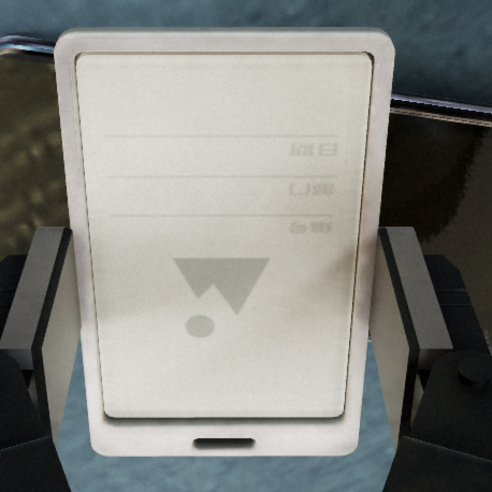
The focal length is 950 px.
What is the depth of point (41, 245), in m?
0.167
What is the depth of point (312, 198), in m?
0.170
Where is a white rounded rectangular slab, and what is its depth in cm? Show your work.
Position in the image: (261, 217)
Edges: (74, 241), (375, 241)
Apparent size = 375 − 74 = 301 px
Real size ≈ 5.5 cm
Distance from the camera = focal length × real size ÷ apparent size = 950 × 5.5 ÷ 301 = 17.4 cm
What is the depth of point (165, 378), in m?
0.190
